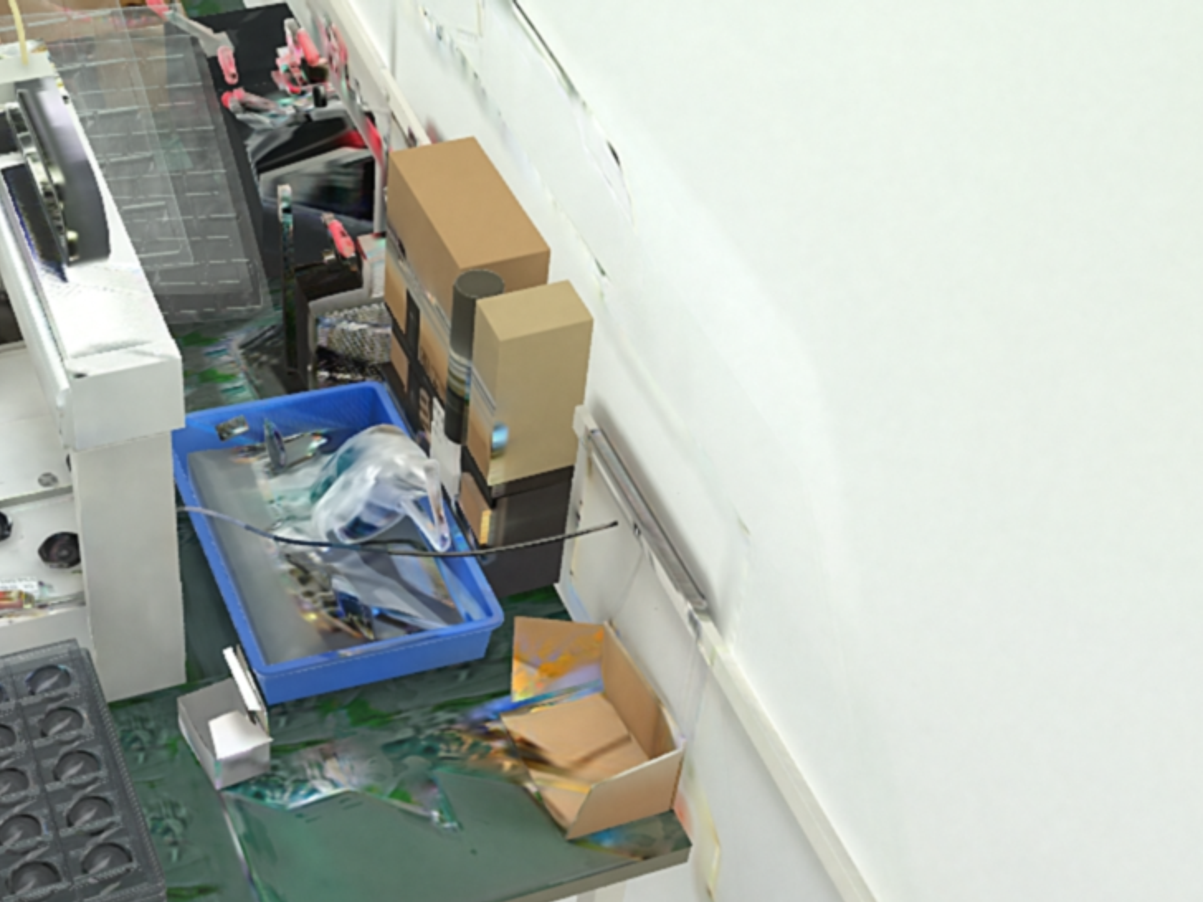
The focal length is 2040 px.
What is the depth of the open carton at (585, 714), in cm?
231.9
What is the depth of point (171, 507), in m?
2.097
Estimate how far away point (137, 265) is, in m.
2.061
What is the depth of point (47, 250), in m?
2.069
